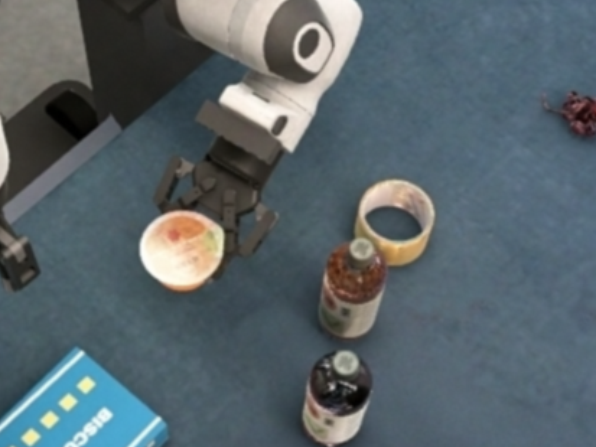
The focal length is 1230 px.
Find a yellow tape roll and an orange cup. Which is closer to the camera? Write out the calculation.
Yellow tape roll: pixel (420, 206), depth: about 147.4 cm
Orange cup: pixel (185, 251), depth: about 133.2 cm
Depths: 133.2 < 147.4
Closer: orange cup
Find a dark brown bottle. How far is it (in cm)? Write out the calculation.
Position in the image: (322, 413)
Edge pixels: (306, 392), (366, 407)
Apparent size = sqrt((366 - 306)^2 + (407 - 392)^2) = 62 px
True size: about 6.5 cm
Depth = focal length * true size / apparent size = 1230 * 6.5 / 62 = 129.0 cm
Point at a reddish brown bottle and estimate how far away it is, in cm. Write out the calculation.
Position in the image: (348, 306)
Edge pixels: (323, 285), (380, 299)
Apparent size = sqrt((380 - 323)^2 + (299 - 285)^2) = 59 px
True size: about 6.7 cm
Depth = focal length * true size / apparent size = 1230 * 6.7 / 59 = 139.7 cm
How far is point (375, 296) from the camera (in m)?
1.331
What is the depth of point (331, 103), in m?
1.563
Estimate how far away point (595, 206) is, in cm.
151.8
